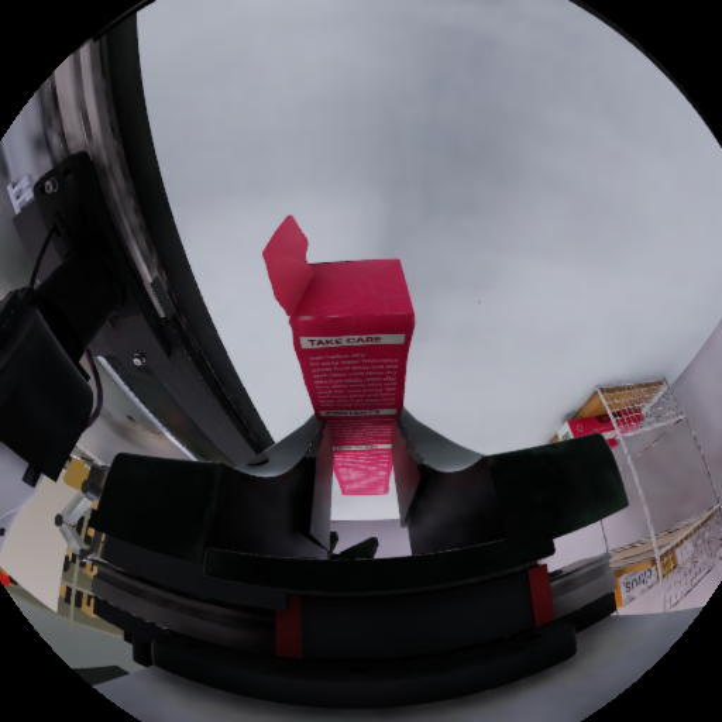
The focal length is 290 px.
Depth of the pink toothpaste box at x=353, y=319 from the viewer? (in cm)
I'd say 7.5 cm.

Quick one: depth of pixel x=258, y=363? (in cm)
Approximately 26.0 cm.

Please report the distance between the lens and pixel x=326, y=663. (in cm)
2.0 cm, roughly.

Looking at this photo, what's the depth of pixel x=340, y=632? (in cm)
Depth: 2.1 cm.

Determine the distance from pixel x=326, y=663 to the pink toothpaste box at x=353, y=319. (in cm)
Around 7.1 cm.

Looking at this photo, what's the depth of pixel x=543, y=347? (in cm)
It's about 24.9 cm away.

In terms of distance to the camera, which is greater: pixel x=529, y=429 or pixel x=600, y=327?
The more distant is pixel x=529, y=429.

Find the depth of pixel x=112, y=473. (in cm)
3.0 cm from the camera.

